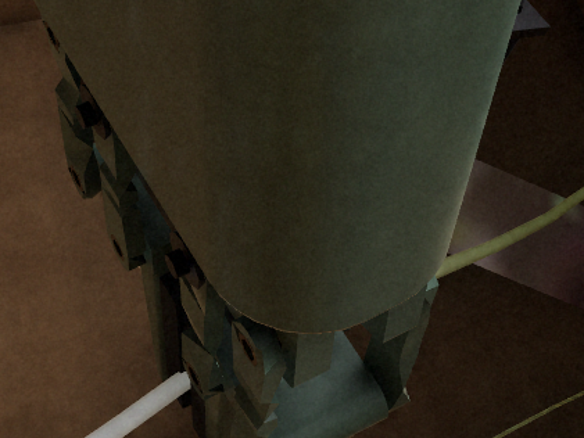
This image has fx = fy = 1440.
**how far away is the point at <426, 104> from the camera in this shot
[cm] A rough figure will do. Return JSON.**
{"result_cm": 17}

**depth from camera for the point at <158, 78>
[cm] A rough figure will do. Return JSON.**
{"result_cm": 19}

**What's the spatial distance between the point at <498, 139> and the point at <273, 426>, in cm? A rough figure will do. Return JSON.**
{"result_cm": 18}

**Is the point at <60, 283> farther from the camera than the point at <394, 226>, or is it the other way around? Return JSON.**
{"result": "point at <60, 283>"}

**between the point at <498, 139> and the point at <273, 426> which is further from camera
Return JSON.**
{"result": "point at <498, 139>"}

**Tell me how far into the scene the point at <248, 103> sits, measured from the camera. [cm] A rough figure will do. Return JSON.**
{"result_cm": 17}

